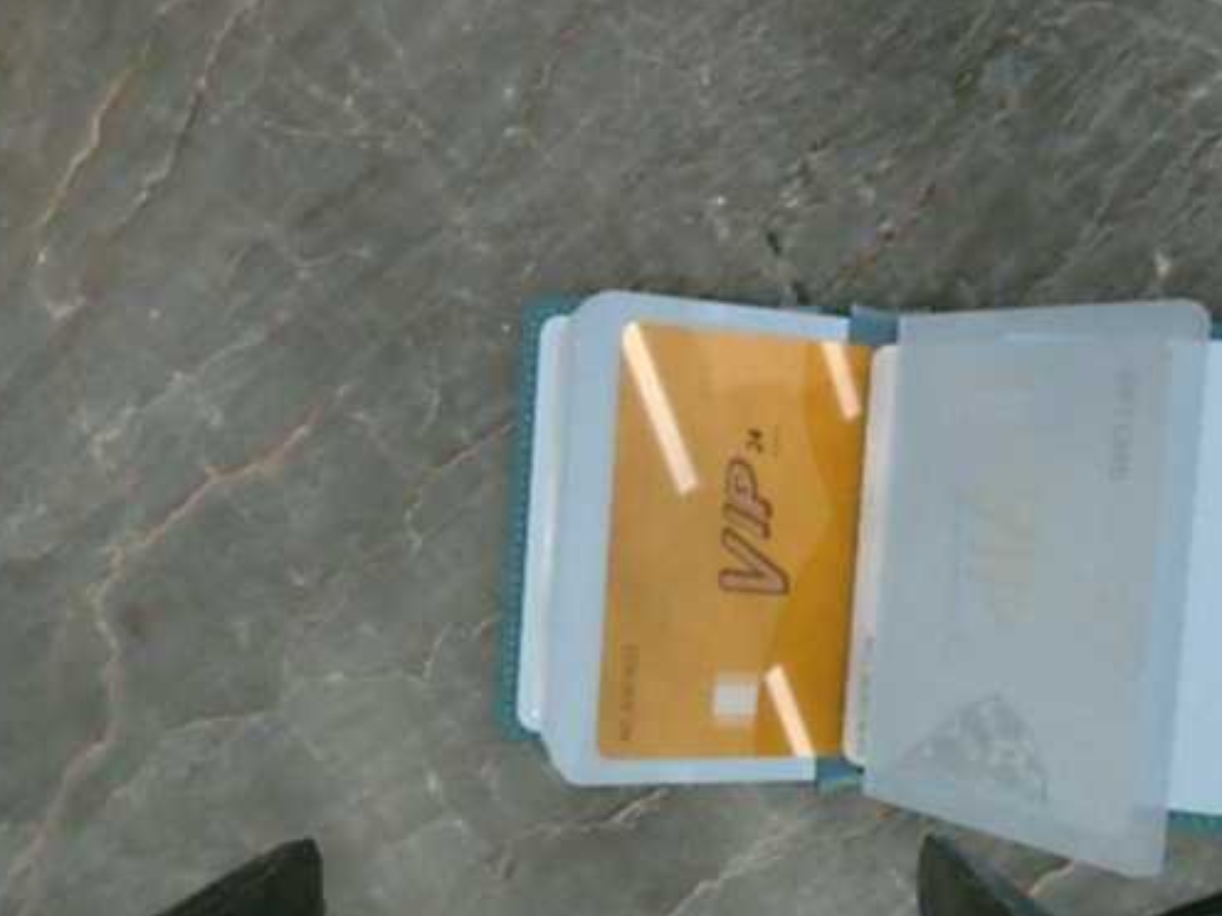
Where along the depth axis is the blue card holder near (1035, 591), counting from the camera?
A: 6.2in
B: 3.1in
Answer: A: 6.2in
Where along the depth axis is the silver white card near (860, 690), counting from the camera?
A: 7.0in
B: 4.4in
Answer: A: 7.0in
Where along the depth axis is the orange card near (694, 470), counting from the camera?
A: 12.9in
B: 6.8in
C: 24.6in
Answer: B: 6.8in
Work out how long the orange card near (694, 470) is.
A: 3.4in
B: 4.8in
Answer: A: 3.4in
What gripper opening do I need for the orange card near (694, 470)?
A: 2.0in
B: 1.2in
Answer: A: 2.0in
